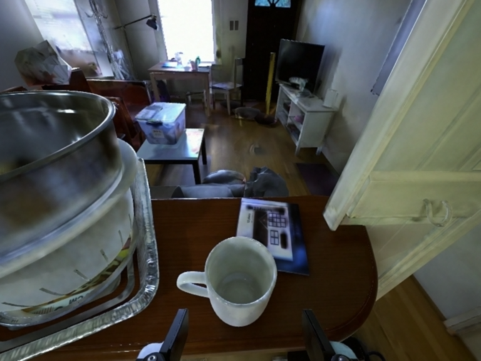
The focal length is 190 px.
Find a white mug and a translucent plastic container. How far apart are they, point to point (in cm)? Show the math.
White mug: pixel (248, 264), depth ≈ 28.4 cm
Translucent plastic container: pixel (168, 115), depth ≈ 173.7 cm
Offset in the image plane ≈ 97.5 cm
Depth offset = 173.7 − 28.4 = 145.3 cm
Straight-line distance = √(offset in the image plane² + depth offset²) = √(97.5² + 145.3²) = 175.0 cm
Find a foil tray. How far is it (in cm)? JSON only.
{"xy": [30, 317], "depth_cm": 23.6}
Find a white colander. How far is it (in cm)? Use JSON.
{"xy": [92, 240], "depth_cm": 21.7}
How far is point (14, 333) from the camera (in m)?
0.243
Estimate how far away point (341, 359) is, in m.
0.098
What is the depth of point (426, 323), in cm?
119.0
